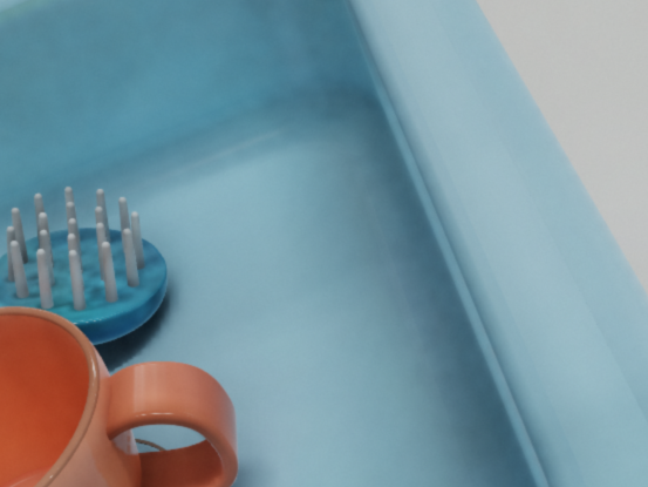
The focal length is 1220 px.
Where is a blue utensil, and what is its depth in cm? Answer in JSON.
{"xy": [108, 291], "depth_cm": 26.0}
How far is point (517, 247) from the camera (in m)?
0.163
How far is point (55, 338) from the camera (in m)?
0.226
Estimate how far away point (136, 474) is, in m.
0.218
